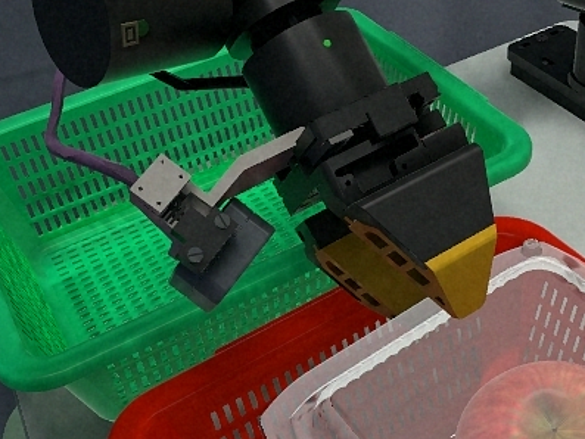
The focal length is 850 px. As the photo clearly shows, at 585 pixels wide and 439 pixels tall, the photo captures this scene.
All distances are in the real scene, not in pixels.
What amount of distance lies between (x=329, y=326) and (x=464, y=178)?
13.0cm

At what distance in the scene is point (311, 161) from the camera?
0.357 meters

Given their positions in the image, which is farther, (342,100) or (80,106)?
(80,106)

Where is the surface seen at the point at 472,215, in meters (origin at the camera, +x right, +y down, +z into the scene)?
(0.072, -0.002, 0.339)

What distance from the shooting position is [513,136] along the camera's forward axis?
0.540 m

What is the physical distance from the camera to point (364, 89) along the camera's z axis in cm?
36.4

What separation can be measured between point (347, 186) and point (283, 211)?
33.2cm

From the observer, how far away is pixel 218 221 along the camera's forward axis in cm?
34.0

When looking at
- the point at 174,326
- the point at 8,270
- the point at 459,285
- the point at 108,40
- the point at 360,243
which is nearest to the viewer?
the point at 108,40

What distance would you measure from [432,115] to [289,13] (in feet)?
0.251

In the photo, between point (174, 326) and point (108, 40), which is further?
point (174, 326)

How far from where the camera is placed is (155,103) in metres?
0.661

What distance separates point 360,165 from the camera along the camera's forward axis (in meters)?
0.346

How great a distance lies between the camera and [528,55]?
2.478ft

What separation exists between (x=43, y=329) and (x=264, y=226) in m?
0.237

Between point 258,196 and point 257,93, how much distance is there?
0.304 m

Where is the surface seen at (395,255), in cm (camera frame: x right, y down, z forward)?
(4.3, 1.5, 35.1)

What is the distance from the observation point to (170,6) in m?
0.332

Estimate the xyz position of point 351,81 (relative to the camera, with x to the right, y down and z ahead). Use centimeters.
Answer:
(2.5, -5.9, 36.3)

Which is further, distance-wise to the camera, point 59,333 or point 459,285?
point 59,333

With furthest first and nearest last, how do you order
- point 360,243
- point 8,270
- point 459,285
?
point 8,270
point 360,243
point 459,285

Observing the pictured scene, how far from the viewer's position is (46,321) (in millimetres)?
561

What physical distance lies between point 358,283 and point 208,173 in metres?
0.325
